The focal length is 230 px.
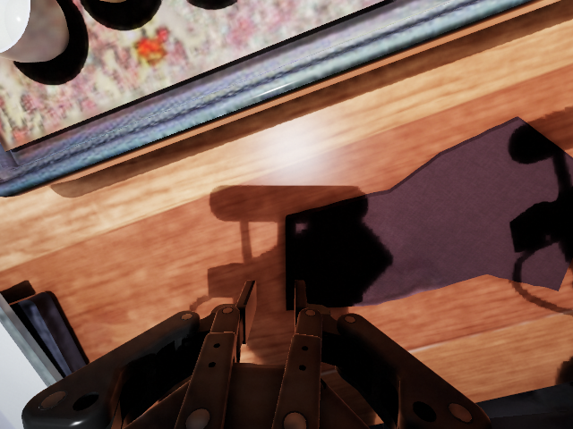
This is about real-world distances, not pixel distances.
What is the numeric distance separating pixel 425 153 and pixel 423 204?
0.141 ft

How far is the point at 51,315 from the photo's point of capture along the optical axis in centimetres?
22.5

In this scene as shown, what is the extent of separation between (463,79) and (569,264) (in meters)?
0.19

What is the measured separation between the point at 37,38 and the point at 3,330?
248 millimetres

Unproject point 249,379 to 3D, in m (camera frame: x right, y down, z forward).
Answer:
(-0.013, 0.057, 0.079)

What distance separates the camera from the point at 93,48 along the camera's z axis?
146mm

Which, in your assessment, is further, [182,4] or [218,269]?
[218,269]

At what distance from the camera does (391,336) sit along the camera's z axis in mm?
227

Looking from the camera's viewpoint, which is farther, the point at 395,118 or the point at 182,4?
the point at 395,118

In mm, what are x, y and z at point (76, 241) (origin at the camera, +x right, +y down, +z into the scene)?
(-204, 26, 222)

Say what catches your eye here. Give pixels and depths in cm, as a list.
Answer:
- dark cloth (358, 249): 20.6 cm

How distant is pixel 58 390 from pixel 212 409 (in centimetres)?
5.2

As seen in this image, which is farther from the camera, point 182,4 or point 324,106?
point 324,106

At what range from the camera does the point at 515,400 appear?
515 mm

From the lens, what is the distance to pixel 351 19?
141 millimetres

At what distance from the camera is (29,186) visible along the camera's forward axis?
15.5 centimetres

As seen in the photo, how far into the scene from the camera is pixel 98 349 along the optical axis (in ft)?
0.80

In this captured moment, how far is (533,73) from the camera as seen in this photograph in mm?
180
